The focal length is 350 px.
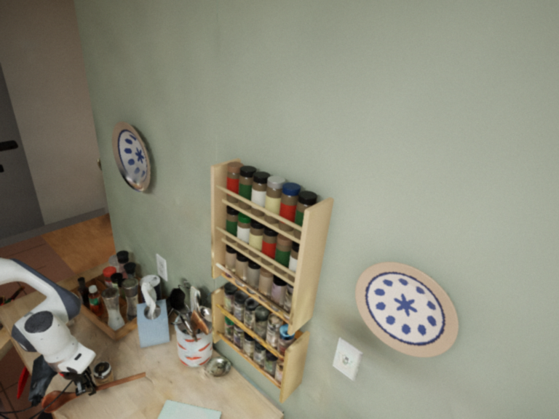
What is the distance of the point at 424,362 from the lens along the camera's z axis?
0.76 m

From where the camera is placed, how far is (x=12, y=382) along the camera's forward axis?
215.1 centimetres

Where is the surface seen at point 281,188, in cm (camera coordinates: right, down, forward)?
(0.4, -4.9, 81.7)

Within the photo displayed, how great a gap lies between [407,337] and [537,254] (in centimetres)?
31.7

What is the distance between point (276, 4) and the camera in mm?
725

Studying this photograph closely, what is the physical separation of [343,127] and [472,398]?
613 mm

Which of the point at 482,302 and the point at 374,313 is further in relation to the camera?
the point at 374,313

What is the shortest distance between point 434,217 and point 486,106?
0.21 metres

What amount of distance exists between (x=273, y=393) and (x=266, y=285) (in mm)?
524

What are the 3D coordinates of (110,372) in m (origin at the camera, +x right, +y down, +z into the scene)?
(-0.591, 0.568, 1.207)

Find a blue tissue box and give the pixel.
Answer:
[155,334]

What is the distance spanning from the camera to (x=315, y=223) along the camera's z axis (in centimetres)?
75.7

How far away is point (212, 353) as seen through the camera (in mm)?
1386

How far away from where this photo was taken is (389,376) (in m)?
0.84

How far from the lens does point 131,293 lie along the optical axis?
4.642 ft

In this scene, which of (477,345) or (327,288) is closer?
(477,345)

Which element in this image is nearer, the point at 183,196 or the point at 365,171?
the point at 365,171

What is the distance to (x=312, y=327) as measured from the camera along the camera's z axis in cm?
97.1
